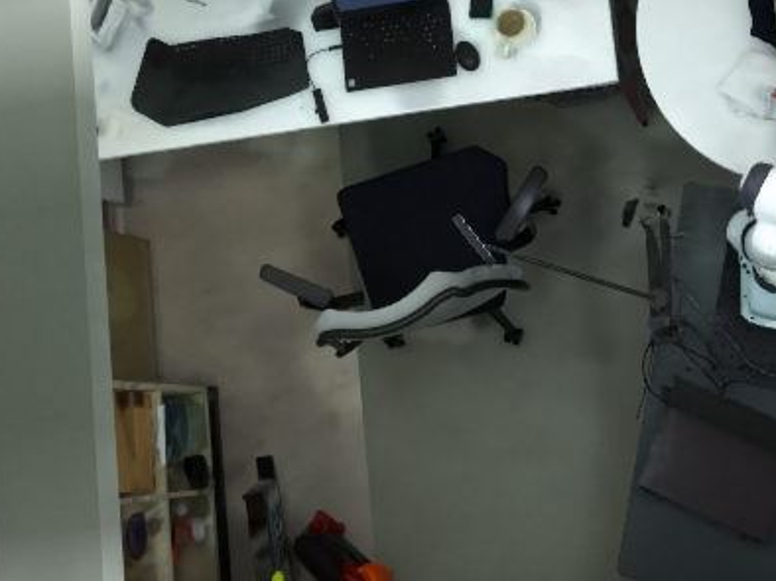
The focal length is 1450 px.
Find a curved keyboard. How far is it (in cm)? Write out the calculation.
Position in the image: (229, 89)
Opposite edges: (215, 37), (221, 115)
Apparent size = sqrt((221 - 215)^2 + (115 - 37)^2) = 78 px
True size ≈ 23.9 cm
Depth = focal length * true size / apparent size = 1450 * 23.9 / 78 = 444.3 cm
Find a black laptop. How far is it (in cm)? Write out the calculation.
Position in the image: (383, 42)
Opposite edges: (340, 26), (449, 7)
Apparent size = sqrt((449 - 340)^2 + (26 - 7)^2) = 111 px
True size ≈ 32.3 cm
Depth = focal length * true size / apparent size = 1450 * 32.3 / 111 = 421.9 cm
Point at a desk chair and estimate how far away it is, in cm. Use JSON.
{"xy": [408, 249], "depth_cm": 434.7}
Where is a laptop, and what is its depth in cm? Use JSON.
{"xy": [721, 434], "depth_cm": 359.5}
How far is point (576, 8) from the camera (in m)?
4.019
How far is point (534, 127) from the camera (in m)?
4.770
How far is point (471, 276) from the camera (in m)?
3.748
